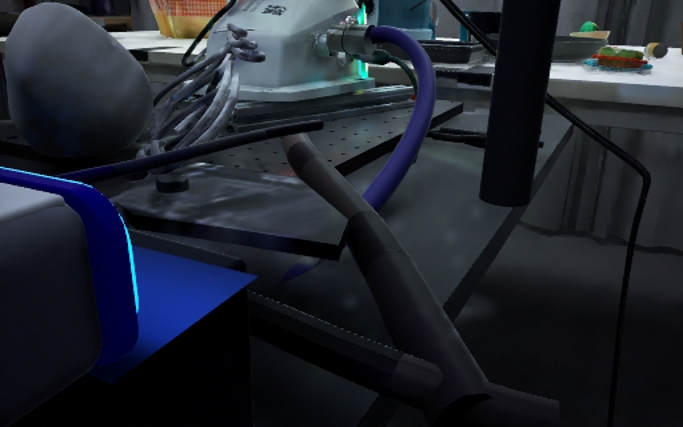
Please verify whether the lens is less than 100 centimeters from the toy burger lettuce @ <635, 54>.
Yes
Please verify whether the lens is less than 6.1 centimeters from the spot at <34, 386>.
No
Please verify whether the lens is less than 300 centimeters from the spot at <586, 7>.
Yes
